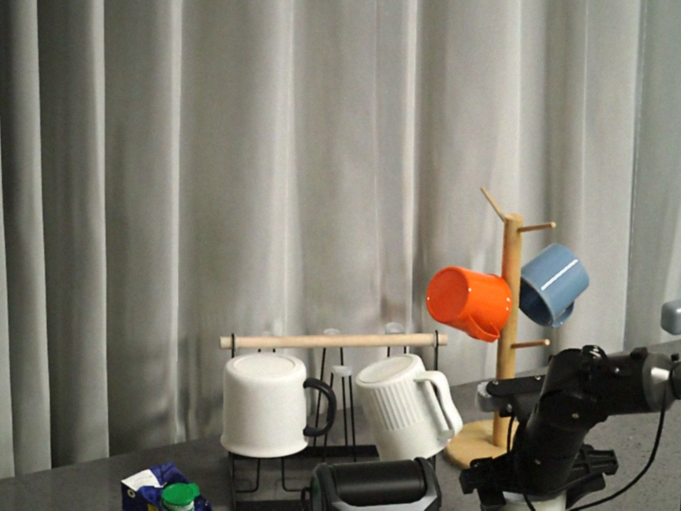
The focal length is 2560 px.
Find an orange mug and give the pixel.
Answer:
(466, 288)

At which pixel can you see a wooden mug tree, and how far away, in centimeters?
[510, 329], 283.1 centimeters

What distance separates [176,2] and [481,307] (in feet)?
1.525

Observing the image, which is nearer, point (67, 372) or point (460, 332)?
point (67, 372)

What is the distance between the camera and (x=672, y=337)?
321.8 cm

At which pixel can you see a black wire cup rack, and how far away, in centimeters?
(395, 333), 281.4 centimeters

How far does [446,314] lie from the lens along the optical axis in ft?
9.088

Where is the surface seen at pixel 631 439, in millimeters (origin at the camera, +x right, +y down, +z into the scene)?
(336, 212, 2944)

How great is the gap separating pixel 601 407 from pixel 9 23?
0.729m

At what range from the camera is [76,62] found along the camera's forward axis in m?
2.667

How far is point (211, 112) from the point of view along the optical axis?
282.8 centimetres

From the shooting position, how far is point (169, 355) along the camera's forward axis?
2854 millimetres

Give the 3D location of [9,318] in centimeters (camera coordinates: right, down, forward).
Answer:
(-35.7, 6.8, 276.1)

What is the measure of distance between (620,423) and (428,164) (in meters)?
0.377

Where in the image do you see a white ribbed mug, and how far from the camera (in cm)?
[400,419], 270.5 cm

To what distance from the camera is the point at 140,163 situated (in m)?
2.762

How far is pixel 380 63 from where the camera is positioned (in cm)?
288.0

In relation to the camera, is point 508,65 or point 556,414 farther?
point 508,65

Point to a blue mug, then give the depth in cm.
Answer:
(548,273), 282.5 cm

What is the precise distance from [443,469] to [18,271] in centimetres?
52.6

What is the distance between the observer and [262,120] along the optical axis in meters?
2.785

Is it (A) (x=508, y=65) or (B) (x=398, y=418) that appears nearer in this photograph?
(B) (x=398, y=418)
